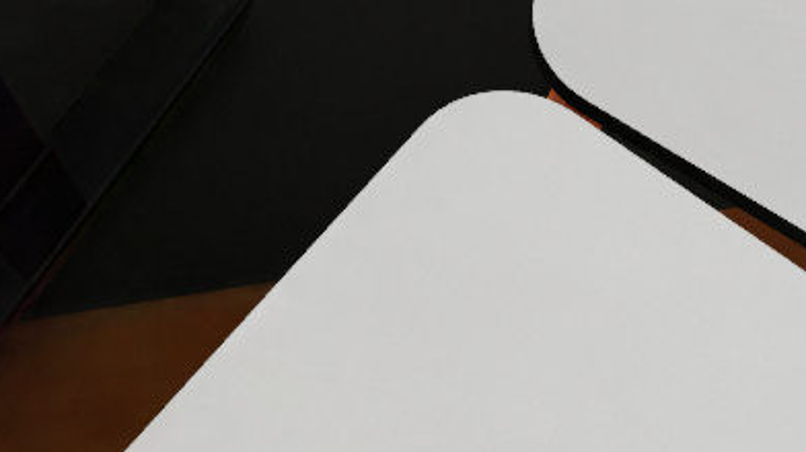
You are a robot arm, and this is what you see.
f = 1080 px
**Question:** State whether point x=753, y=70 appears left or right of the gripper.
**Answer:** Right.

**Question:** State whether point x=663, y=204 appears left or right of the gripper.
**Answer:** Right.

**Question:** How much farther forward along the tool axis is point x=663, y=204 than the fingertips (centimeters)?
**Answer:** 27.0 centimeters.

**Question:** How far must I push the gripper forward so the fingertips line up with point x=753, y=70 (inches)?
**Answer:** 12.1 inches.

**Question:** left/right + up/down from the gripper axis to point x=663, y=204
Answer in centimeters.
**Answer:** Right 6.4 centimeters; down 8.1 centimeters.

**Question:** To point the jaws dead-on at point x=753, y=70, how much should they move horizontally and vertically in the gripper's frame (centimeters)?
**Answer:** Right 10.3 centimeters; down 4.0 centimeters.

